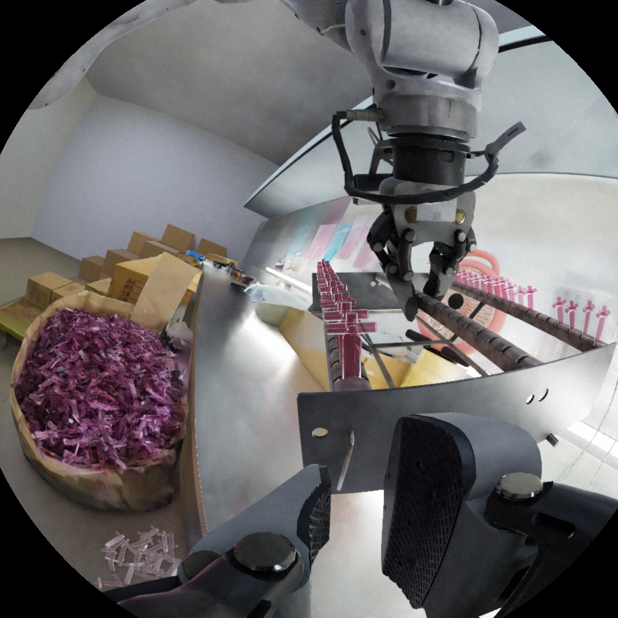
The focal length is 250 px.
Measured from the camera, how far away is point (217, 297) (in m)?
1.04

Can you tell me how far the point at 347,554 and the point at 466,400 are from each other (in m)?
0.21

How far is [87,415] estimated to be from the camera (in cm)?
18.0

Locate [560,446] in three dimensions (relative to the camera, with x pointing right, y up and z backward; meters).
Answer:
(0.524, -0.291, -0.255)

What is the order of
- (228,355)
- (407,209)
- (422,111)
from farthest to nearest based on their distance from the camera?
(228,355)
(407,209)
(422,111)

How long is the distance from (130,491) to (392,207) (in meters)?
0.38

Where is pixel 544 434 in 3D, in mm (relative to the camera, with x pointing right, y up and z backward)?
(136, -74, -82)

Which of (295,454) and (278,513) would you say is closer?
(278,513)

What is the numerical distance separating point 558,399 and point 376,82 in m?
0.22

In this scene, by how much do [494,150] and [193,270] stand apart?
672 mm

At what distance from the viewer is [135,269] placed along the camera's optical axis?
2.423 ft

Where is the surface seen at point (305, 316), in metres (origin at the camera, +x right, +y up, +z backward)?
(-0.012, -0.026, -0.824)

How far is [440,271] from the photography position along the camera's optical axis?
0.19 metres

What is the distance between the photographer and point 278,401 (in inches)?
16.37

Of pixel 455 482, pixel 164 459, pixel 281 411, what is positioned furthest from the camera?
pixel 281 411

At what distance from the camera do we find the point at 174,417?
0.26m

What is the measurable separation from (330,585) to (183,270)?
686mm

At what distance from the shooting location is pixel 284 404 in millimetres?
416

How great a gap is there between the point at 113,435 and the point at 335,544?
0.26m

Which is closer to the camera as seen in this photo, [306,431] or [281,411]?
[306,431]

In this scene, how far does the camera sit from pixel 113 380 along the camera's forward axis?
237mm

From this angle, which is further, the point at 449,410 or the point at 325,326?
the point at 325,326

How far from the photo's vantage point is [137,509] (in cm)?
18.5
